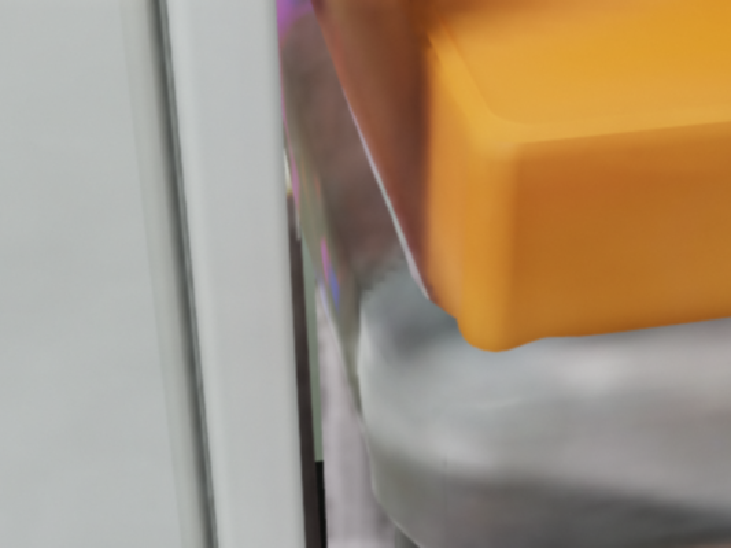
Find the depth of the point at x=468, y=167.
That's 13.4 inches.
Find the depth of the point at x=368, y=413.
That's 15.0 inches.
Find the depth of the point at x=88, y=85.
That's 13.1 inches.
Find the depth of the point at x=276, y=218.
That's 14.1 inches.
Find the depth of the point at x=717, y=170.
That's 13.5 inches.
Find the depth of the point at x=456, y=223.
That's 14.0 inches.
What distance separates the point at x=632, y=267 from the camera?
The depth is 13.8 inches.
Say how far the point at x=88, y=85 is from the point at x=276, y=218.
About 2.0 inches apart.
